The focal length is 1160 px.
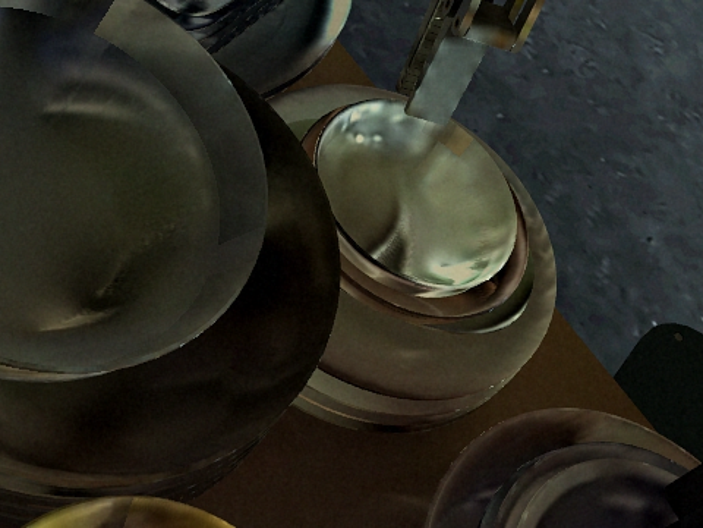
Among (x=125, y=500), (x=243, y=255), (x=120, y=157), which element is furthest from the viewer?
(x=120, y=157)

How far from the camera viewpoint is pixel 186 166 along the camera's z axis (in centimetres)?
49.1

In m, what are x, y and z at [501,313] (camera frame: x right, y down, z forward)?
(0.078, 0.025, 0.603)

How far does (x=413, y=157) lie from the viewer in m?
0.62

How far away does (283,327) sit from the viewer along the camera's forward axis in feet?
1.60

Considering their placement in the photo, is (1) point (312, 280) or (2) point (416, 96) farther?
(2) point (416, 96)

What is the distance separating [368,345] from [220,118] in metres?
0.15

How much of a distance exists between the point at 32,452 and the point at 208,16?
0.25 m

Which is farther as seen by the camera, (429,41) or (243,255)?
(429,41)

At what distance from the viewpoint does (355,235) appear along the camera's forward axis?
586mm

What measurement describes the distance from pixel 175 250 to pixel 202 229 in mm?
14

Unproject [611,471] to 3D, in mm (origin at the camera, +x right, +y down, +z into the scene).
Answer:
(114, 91, 511)

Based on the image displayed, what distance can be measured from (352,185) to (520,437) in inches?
6.28

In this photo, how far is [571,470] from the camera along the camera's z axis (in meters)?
0.50

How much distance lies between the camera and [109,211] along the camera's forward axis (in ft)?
1.61

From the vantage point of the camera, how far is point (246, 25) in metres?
0.63

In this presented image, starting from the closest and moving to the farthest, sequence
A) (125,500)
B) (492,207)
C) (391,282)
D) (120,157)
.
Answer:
(125,500) < (120,157) < (391,282) < (492,207)

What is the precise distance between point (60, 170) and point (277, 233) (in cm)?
9.7

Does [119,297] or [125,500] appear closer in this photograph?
[125,500]

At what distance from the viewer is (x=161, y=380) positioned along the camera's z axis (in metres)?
0.47

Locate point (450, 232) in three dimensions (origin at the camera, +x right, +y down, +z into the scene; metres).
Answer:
(0.052, -0.017, 0.615)

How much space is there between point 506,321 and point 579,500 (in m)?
0.12

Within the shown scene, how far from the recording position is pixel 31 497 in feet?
1.39
